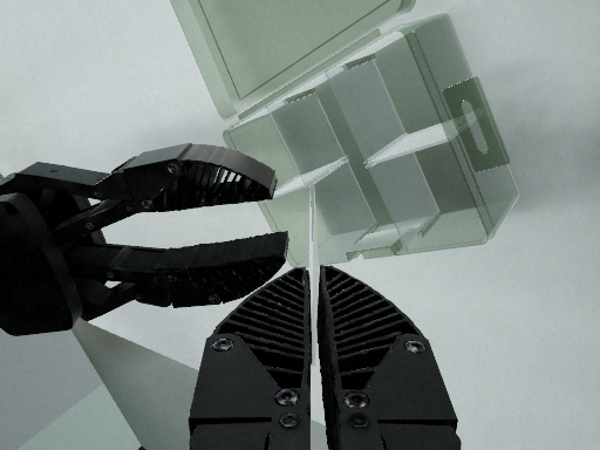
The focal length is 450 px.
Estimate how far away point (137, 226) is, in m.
0.603
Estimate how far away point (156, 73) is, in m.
0.414
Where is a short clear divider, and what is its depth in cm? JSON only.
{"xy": [424, 135], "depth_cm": 24.6}
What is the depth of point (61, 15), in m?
0.471
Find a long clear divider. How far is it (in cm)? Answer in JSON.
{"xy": [376, 114], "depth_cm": 25.9}
